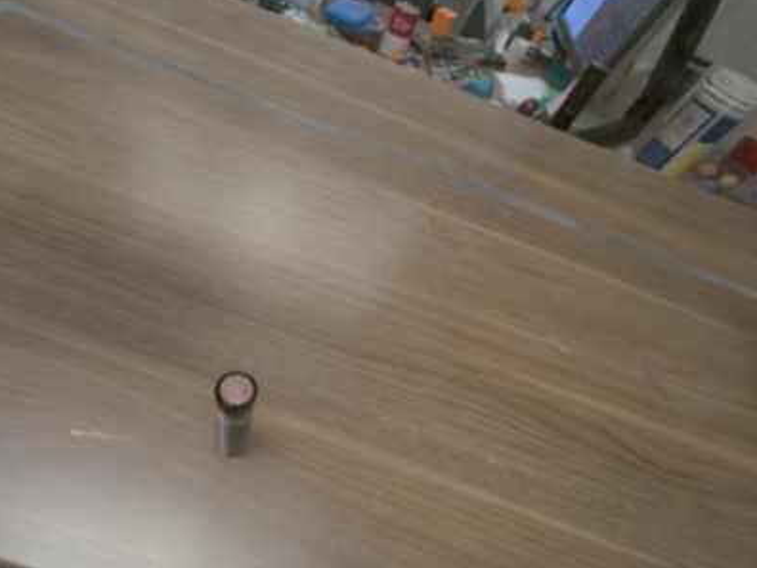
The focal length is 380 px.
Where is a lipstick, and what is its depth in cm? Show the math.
Position in the image: (230, 394)
Edges: (236, 371), (236, 424)
Apparent span = 424 - 371 = 53 px
True span ~ 2.4 cm
Depth = focal length * true span / apparent span = 380 * 2.4 / 53 = 17.2 cm
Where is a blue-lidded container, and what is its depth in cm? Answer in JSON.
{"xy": [352, 12], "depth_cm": 82.7}
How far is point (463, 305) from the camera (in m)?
0.34
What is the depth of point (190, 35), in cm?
49.6
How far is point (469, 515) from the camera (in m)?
0.24
